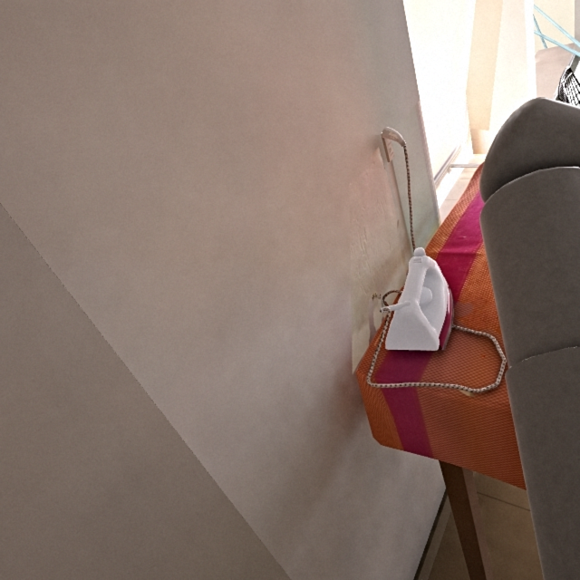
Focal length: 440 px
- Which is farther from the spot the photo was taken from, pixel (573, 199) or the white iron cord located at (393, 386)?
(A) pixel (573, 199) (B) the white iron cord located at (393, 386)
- B
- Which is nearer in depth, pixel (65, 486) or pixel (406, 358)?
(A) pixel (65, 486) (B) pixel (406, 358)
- A
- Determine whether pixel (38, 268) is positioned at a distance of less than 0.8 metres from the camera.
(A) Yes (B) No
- A
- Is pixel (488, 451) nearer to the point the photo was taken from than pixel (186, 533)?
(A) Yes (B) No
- B
